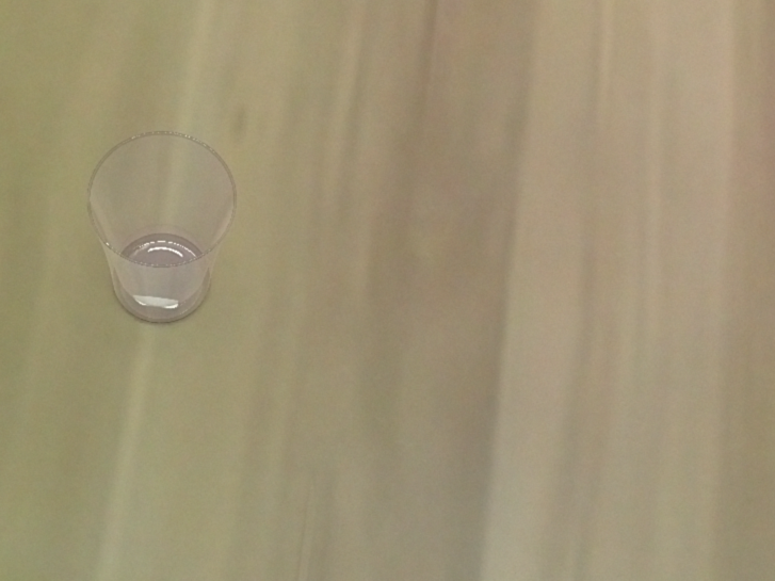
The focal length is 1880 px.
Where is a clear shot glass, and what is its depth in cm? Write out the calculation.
Location: (151, 221)
Opposite edges: (102, 246), (236, 201)
Size in the image = sqrt((236 - 102)^2 + (246 - 201)^2) = 141 px
Actual size: about 3.2 cm
Depth = focal length * actual size / size in the image = 1880 * 3.2 / 141 = 42.7 cm
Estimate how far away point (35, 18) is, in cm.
49.6
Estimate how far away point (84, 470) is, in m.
0.452
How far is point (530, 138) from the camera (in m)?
0.510
